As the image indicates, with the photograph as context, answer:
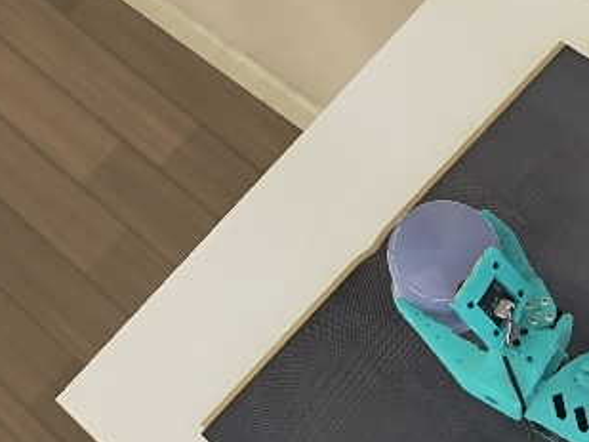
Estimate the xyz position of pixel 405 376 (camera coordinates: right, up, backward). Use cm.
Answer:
(7.4, -10.5, -87.9)

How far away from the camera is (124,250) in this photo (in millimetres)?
1727

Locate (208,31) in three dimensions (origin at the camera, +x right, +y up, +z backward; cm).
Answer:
(-11.6, 25.6, -171.4)

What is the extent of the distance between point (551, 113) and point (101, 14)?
3.480ft

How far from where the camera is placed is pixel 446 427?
0.864 meters

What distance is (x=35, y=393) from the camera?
1.672 meters

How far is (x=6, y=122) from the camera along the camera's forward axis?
181.3cm

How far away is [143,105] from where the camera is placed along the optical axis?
1799 millimetres

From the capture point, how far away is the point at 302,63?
155.9 centimetres

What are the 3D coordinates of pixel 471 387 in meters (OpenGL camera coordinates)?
(0.106, -0.099, -0.778)

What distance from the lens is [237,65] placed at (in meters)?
1.722

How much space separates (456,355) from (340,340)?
0.130m

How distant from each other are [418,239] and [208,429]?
20.7cm

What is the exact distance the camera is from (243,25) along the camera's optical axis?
1.598m

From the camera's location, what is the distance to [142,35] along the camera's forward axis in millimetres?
1838
